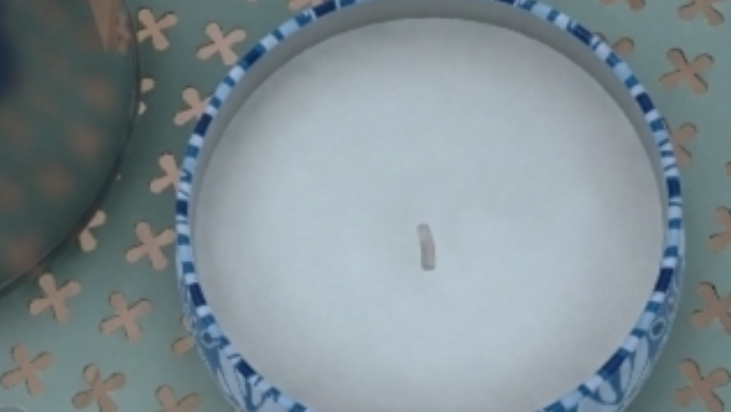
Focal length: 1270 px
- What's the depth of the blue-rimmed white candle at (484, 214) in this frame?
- I'd estimate 0.154 m.
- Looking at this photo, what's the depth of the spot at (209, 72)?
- Somewhere near 0.194 m.
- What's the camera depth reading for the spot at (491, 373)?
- Close to 0.146 m.
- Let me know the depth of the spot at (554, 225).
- Somewhere near 0.153 m.
